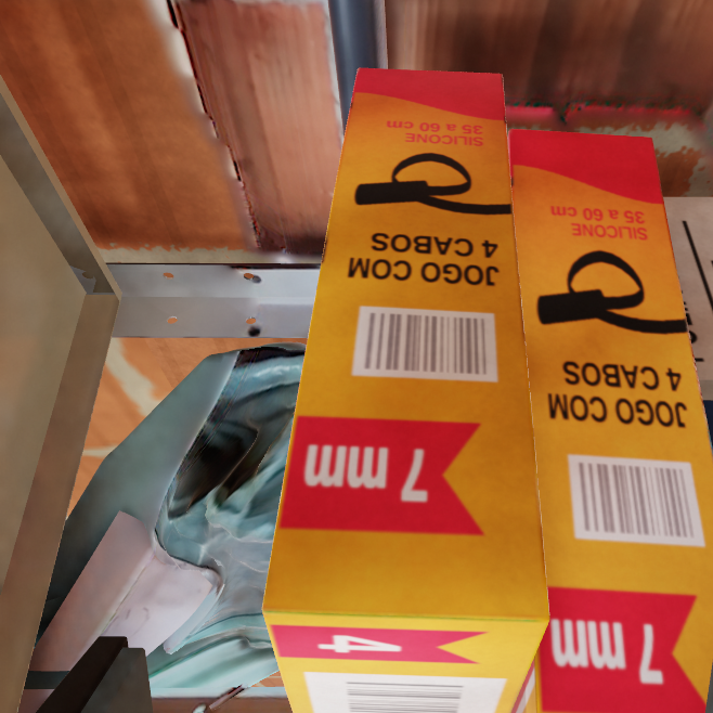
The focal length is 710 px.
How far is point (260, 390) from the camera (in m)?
0.427
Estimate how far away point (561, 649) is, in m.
0.166
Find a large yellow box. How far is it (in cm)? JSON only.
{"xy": [455, 617], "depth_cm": 13.2}
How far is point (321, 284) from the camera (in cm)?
18.7
